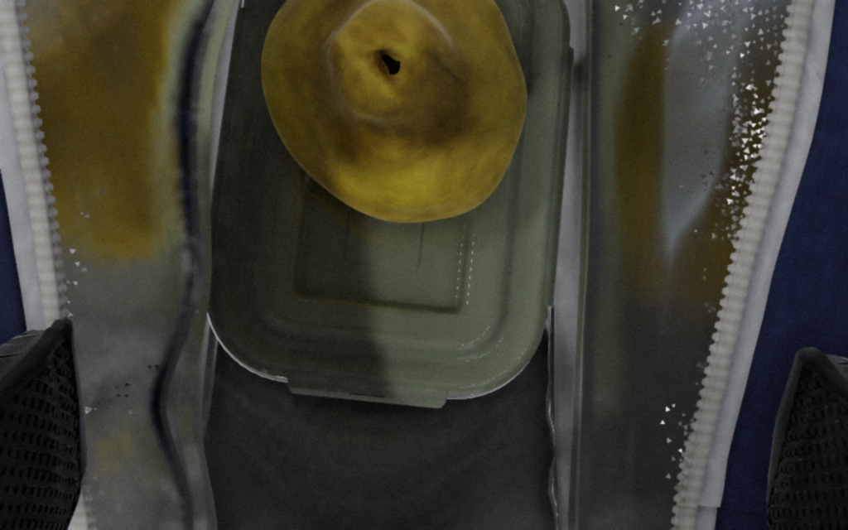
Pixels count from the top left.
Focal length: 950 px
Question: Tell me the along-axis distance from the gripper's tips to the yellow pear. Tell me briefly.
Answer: The yellow pear: 9.3 centimetres.

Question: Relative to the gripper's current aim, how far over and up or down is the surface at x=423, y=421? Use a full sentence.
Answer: Move the gripper 0.4 centimetres to the left and 13.1 centimetres down.

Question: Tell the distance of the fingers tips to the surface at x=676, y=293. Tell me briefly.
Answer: My estimate: 11.6 centimetres.

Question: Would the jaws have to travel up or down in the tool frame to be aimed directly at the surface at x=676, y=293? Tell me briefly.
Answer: Go down.

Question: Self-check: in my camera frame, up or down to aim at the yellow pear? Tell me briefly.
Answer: That's a move up.

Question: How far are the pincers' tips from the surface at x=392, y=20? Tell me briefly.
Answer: Close to 10.5 centimetres.

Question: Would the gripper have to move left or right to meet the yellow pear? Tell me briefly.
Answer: Left for the yellow pear.

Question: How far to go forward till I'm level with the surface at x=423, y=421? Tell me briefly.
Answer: Close to 17.6 centimetres.

